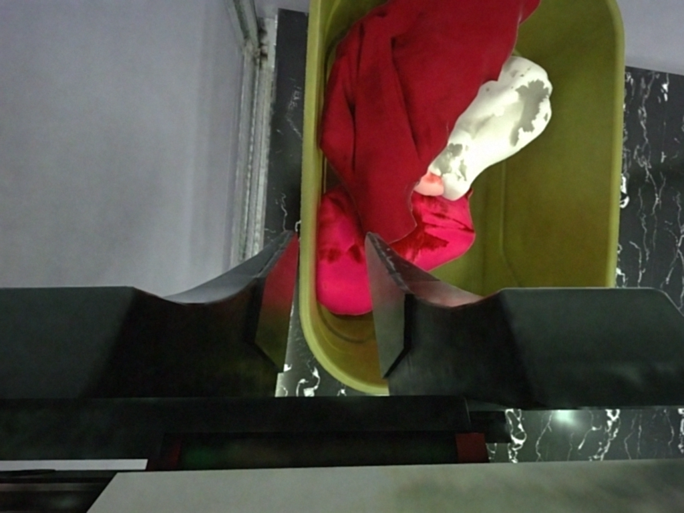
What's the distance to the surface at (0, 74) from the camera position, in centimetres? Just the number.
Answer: 11.3
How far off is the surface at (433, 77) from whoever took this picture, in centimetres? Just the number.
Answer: 24.8
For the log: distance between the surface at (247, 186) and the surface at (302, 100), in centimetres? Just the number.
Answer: 13.6
